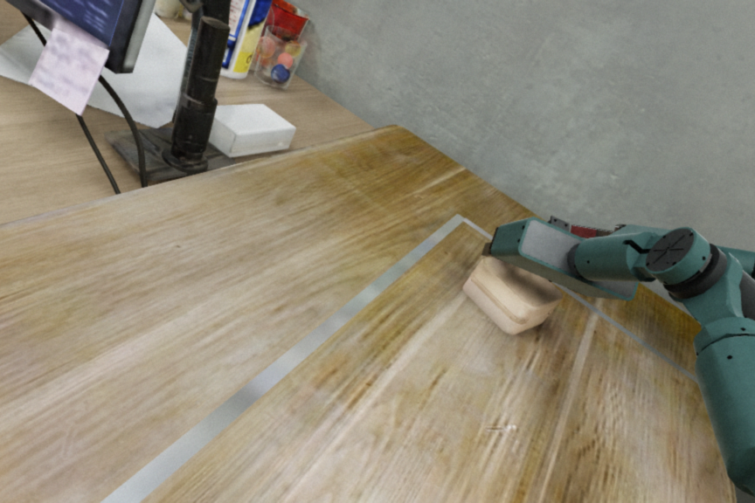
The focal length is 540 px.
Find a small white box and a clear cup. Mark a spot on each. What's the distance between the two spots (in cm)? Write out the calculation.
Small white box: pixel (256, 133), depth ≈ 81.4 cm
Clear cup: pixel (276, 46), depth ≈ 106.0 cm
Difference across the image ≈ 22.6 cm
Depth difference = 106.0 - 81.4 = 24.6 cm
Total distance = sqrt(difference across the image^2 + depth difference^2) = sqrt(22.6^2 + 24.6^2) = 33.4 cm
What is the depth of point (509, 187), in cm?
108.1
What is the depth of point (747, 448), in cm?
31.2
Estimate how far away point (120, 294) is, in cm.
46.5
